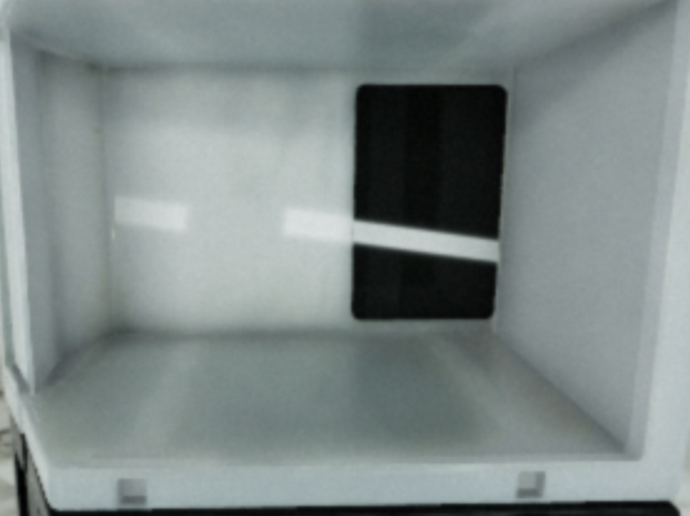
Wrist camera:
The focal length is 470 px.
Question: How wide is the black slab at column 404, row 175, so I know how far to open the claw in inches?
Answer: 2.1 inches

Question: Estimate how far from the lens the black slab at column 404, row 175 is. I need it in inches.
Answer: 6.7 inches

Question: Whats the length of the black slab at column 404, row 175
I need it in inches.
Answer: 3.4 inches

